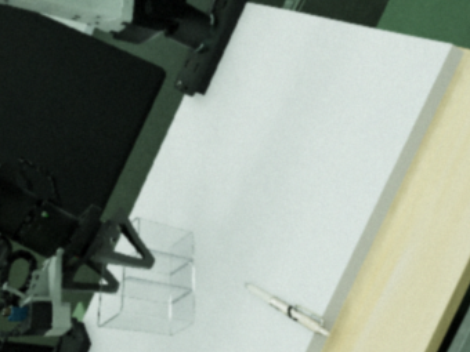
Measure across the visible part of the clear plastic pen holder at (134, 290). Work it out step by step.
Actual size ≈ 13.6 cm
Edges: (144, 332), (154, 222)
Apparent size = √((154 - 144)² + (332 - 222)²) = 110 px
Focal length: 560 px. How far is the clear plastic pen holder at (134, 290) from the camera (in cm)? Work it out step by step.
Distance = focal length · actual size / apparent size = 560 · 13.6 / 110 = 69.2 cm
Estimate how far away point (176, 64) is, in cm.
263.8
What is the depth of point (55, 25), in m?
1.25
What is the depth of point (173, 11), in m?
0.81
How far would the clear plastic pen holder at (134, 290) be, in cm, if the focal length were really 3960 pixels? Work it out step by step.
Distance = focal length · actual size / apparent size = 3960 · 13.6 / 110 = 489.6 cm
